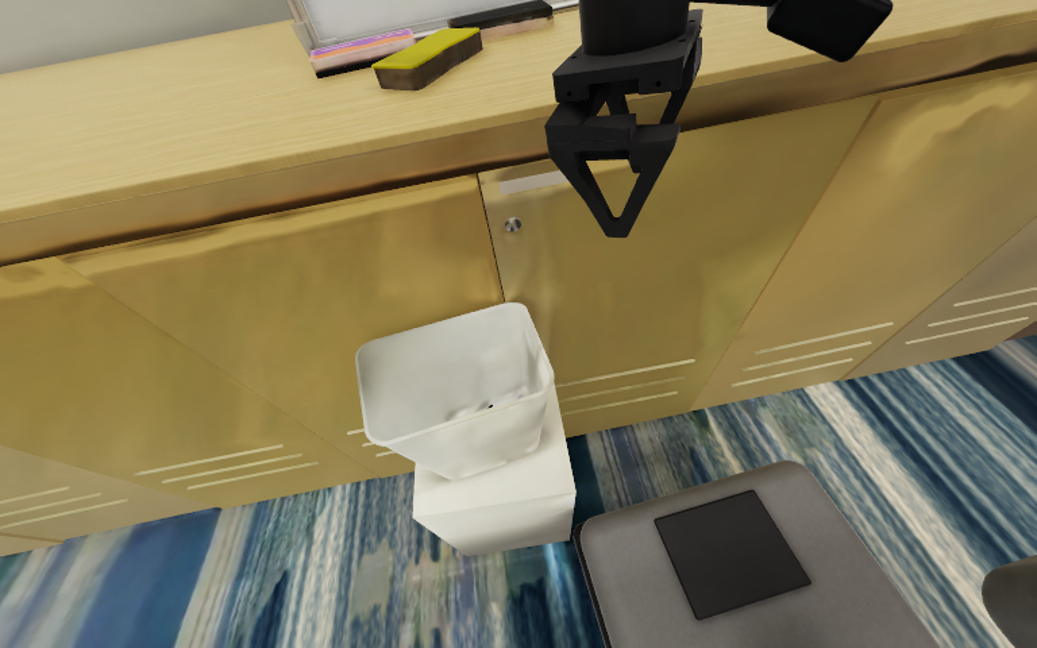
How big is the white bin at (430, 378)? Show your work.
Real size ≈ 23.1 cm
Edge pixels: (363, 424), (553, 371)
Size in pixels = √((553 − 363)² + (424 − 371)²) = 197 px
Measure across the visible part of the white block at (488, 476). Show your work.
Real size ≈ 24.1 cm
Edge pixels: (414, 491), (569, 460)
Size in pixels = √((569 − 414)² + (491 − 460)²) = 158 px
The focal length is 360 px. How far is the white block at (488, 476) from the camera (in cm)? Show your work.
Distance from the camera = focal length × real size / size in pixels = 360 × 24.1 / 158 = 54.9 cm
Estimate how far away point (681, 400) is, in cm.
89.3
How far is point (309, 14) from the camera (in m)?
0.449
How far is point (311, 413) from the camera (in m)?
0.647
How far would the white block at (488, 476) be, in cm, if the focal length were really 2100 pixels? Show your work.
Distance from the camera = focal length × real size / size in pixels = 2100 × 24.1 / 158 = 320.3 cm
